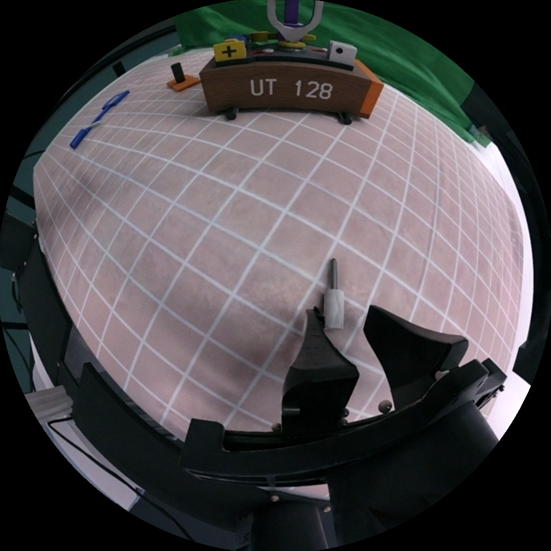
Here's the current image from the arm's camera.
You're trying to reach the spot at (200, 147). Move left or right?
=> From what I can see, left.
Please report the up or down distance, in the wrist camera image, between the gripper's pointing line and the orange board at (191, 80). Measure in mm.
=> About 335 mm up.
Is the tool tip left of the orange board at (191, 80)? Reply YES or NO.
=> NO
Can you tell me how I should move the hand, sideways, vertically and forward or back, to get to the pin at (333, 294)? Measure in mm.
=> 3 mm left, 12 mm up and 11 mm forward, gripper frame.
For pointing straight at the box at (251, 83), is the needed shift up or down in the camera frame?
=> Should be up.
